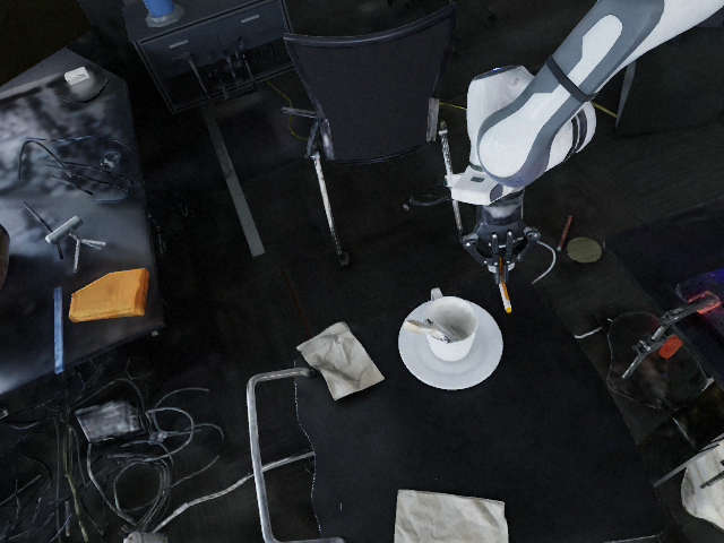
Could you check if the white mug at column 457, row 315 is closer to the camera than 2 m?
Yes.

Roughly how far is the office chair at column 381, row 104 from the power box at column 104, row 423 in the actual scene (meters)? Number only.
1.37

Give me the range from the camera to the office chair at column 381, row 104. (Unit: meters) Number only.
1.41

